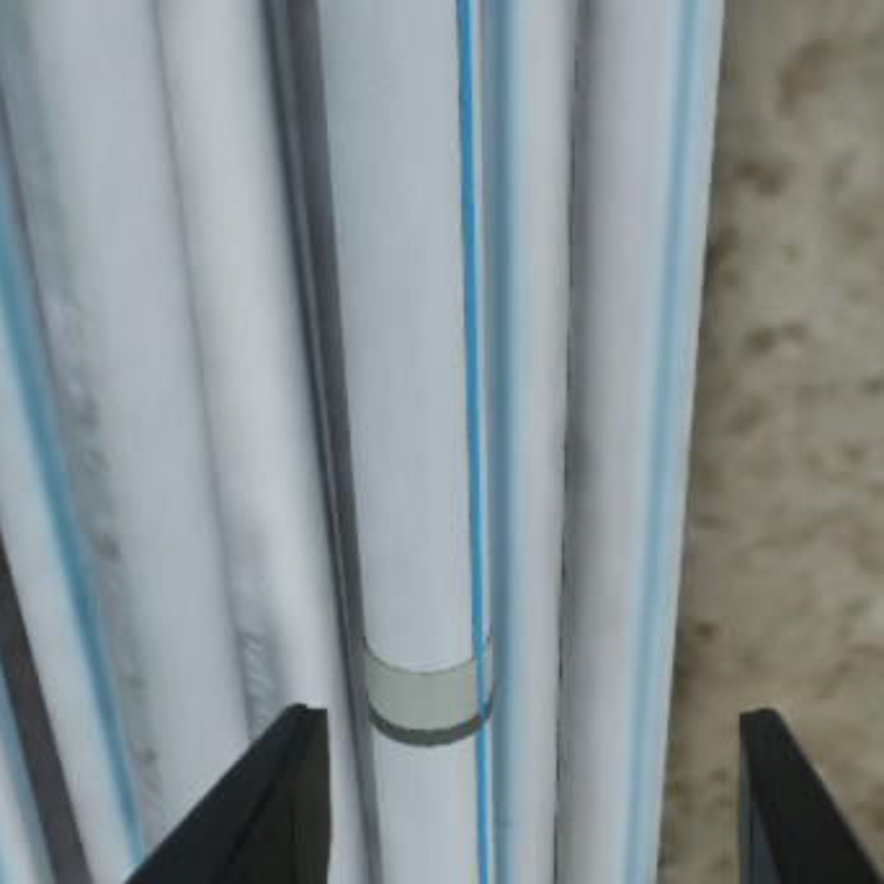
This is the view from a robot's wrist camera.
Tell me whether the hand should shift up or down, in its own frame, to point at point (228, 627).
down
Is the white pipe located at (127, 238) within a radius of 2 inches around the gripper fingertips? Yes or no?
No.
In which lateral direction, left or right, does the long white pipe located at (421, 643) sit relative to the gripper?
left
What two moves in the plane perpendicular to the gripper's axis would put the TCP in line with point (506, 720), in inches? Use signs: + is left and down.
0.4, 1.3
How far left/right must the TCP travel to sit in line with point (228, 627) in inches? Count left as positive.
1.7
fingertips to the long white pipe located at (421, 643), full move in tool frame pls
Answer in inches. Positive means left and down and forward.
0.7, 0.4, 3.0
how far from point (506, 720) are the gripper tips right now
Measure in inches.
4.1
